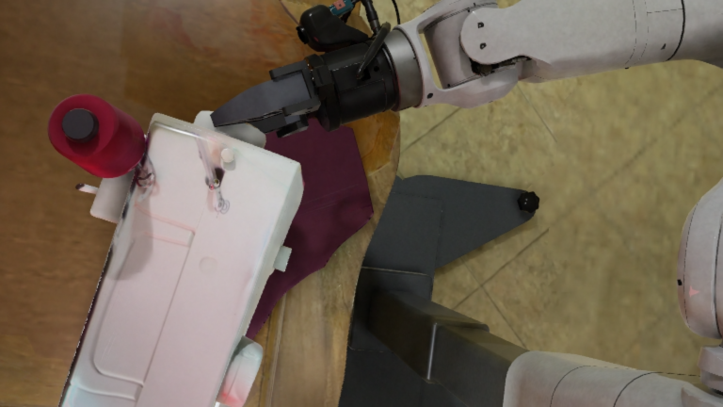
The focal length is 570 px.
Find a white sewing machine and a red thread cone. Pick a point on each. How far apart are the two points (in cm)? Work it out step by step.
White sewing machine: pixel (170, 303), depth: about 45.0 cm
Red thread cone: pixel (88, 121), depth: about 35.7 cm
Difference across the image: about 13.3 cm
Depth difference = 45.0 - 35.7 = 9.3 cm
Distance = sqrt(difference across the image^2 + depth difference^2) = sqrt(13.3^2 + 9.3^2) = 16.2 cm
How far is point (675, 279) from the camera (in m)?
1.859
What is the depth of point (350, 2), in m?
0.542
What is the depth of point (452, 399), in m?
1.649
